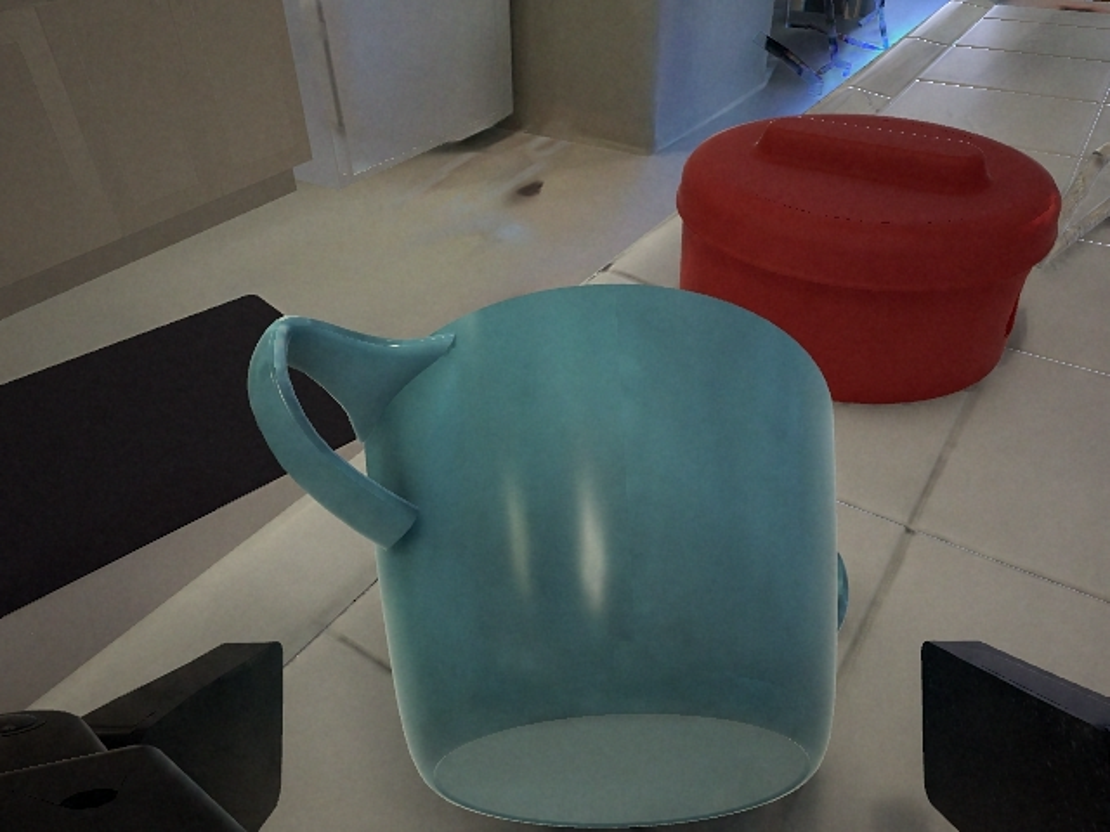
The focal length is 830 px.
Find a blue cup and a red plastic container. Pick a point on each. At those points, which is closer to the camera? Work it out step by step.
Blue cup: pixel (561, 678), depth ≈ 11.1 cm
Red plastic container: pixel (940, 221), depth ≈ 24.1 cm
Comparison: 11.1 < 24.1
Answer: blue cup
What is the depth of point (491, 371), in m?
0.13
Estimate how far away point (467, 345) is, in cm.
13.9
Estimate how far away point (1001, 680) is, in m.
0.09
